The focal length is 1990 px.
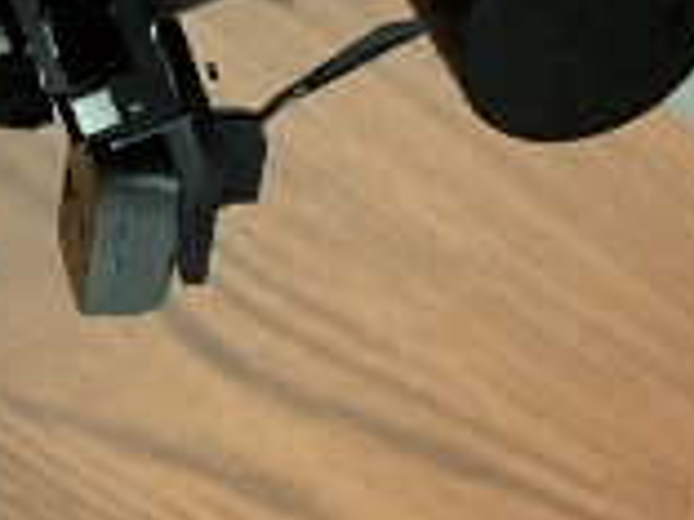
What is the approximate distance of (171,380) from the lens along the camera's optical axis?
731mm

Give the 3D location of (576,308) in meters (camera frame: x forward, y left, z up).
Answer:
(0.936, -0.105, -0.022)

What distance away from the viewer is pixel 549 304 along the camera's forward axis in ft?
3.018

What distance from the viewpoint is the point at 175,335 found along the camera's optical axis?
0.734m

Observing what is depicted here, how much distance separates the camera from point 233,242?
76.2 centimetres

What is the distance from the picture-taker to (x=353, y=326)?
813mm

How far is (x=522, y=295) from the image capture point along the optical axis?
90.5cm

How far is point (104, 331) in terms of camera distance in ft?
2.319

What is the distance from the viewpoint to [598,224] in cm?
95.6

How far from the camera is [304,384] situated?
2.584 feet
